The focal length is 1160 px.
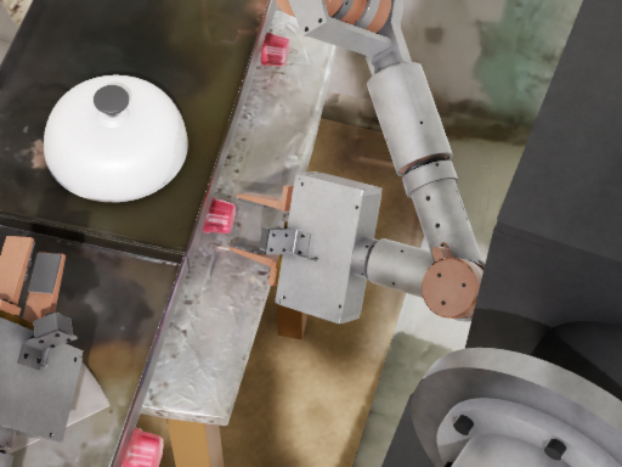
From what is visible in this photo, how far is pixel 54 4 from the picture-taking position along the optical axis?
1443 millimetres

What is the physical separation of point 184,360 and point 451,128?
127.2cm

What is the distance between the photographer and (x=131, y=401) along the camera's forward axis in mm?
1138

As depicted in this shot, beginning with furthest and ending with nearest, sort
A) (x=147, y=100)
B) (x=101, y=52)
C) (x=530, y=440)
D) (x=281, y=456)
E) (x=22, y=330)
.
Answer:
(x=281, y=456)
(x=101, y=52)
(x=147, y=100)
(x=22, y=330)
(x=530, y=440)

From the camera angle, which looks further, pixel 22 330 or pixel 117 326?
pixel 117 326

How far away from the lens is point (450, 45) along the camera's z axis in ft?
7.43

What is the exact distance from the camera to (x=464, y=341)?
2.10 meters

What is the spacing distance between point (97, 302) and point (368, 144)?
4.059ft

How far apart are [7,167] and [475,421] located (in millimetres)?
812

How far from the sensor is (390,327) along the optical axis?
2.11 metres

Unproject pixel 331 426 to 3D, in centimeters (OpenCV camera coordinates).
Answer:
(3.4, 33.1, 200.0)

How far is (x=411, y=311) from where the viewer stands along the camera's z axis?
84.10 inches

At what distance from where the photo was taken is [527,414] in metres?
0.60

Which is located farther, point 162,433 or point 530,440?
point 162,433

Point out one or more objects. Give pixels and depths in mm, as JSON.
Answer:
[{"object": "round hollow dome", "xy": [90, 158], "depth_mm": 1249}]

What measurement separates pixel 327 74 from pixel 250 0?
0.13 metres

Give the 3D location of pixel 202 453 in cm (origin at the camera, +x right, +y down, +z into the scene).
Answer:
(-12.5, 25.2, 133.8)

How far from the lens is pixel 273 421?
200.4 cm
